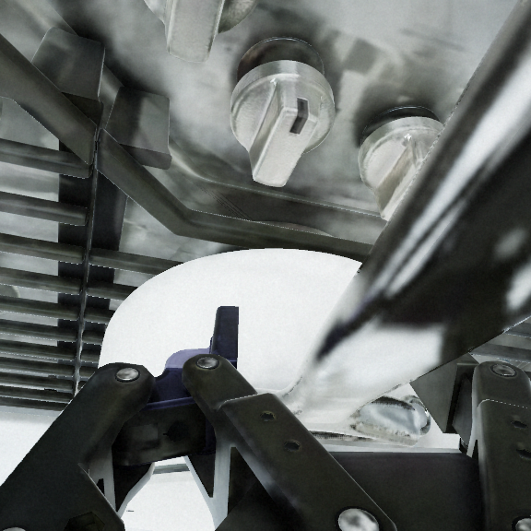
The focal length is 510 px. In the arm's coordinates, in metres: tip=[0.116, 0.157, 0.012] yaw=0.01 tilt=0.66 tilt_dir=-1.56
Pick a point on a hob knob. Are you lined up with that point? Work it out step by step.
Hob knob: at (281, 119)
Spot straight below the gripper: (304, 147)
Offset right in the picture: about -0.015 m
Offset up in the picture: about 0.030 m
Picture right, in the arm's axes = (cos(yaw), sin(yaw)) = (cos(0.01), sin(0.01)) = (1.000, 0.010)
Picture up, in the arm's axes = (-sin(yaw), cos(yaw)) = (-0.010, 1.000)
Move = offset right * picture right + offset up * picture up = -0.015 * (1.000, 0.010) + 0.030 * (-0.010, 1.000) = (-0.015, 0.030) m
Target = tip + move = (0.116, 0.157) + (-0.015, 0.030) = (0.101, 0.187) m
Distance to move = sqrt((-0.015)^2 + 0.030^2) = 0.034 m
Lined up (within 0.02 m)? 0.034 >= 0.02, so no
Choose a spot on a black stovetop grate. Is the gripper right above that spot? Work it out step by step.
Black stovetop grate: at (131, 142)
Spot straight below the gripper: (304, 147)
Offset right in the picture: about -0.074 m
Offset up in the picture: about 0.003 m
Picture right, in the arm's axes = (cos(yaw), sin(yaw)) = (cos(0.01), sin(0.01)) = (1.000, 0.010)
Picture up, in the arm's axes = (-sin(yaw), cos(yaw)) = (-0.010, 1.000)
Move = offset right * picture right + offset up * picture up = -0.074 * (1.000, 0.010) + 0.003 * (-0.010, 1.000) = (-0.074, 0.002) m
Target = tip + move = (0.116, 0.157) + (-0.074, 0.002) = (0.042, 0.159) m
Distance to move = sqrt((-0.074)^2 + 0.002^2) = 0.074 m
Lined up (within 0.02 m)? 0.074 >= 0.02, so no
